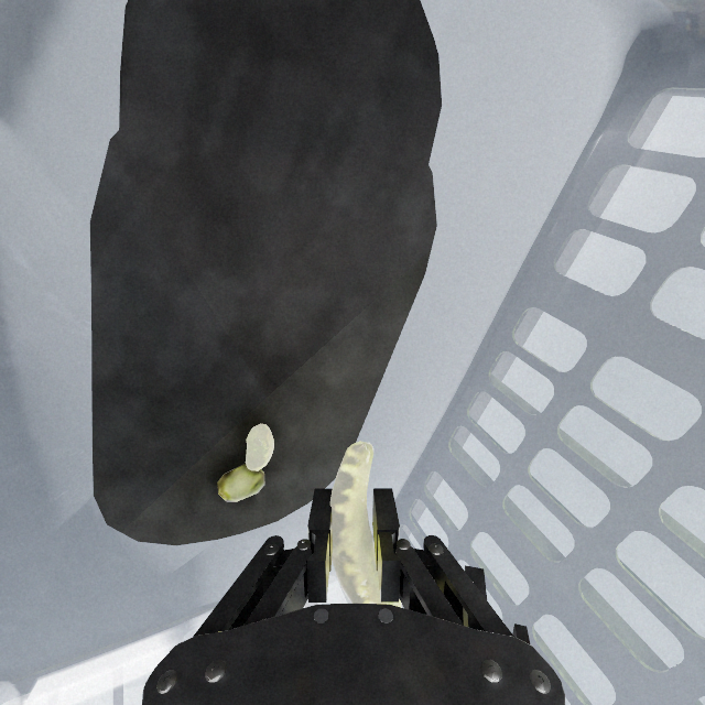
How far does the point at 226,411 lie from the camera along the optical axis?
0.573ft

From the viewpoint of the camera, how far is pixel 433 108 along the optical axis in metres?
0.138

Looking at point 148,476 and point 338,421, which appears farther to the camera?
point 338,421

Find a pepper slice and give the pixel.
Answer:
[238, 487]

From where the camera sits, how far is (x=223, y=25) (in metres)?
0.097

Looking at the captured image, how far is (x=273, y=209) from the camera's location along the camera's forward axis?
0.131 metres

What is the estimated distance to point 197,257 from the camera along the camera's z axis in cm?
12.8

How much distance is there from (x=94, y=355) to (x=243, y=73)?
10.2 centimetres

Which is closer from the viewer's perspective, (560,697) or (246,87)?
(560,697)

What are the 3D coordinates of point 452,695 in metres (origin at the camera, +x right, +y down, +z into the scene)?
(0.021, 0.071, 0.077)

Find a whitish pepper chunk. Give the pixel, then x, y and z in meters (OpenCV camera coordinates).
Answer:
(260,448), at (-0.044, 0.046, 0.178)

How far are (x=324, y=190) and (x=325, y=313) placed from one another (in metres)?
0.054

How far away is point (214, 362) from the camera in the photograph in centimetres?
15.6

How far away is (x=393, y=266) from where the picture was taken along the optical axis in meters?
0.173

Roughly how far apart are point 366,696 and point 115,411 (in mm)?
127

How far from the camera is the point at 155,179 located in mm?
109

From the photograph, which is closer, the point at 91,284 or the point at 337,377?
the point at 91,284

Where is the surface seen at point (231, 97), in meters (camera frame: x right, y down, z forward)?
(-0.034, -0.073, 0.107)

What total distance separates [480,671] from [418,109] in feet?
0.545
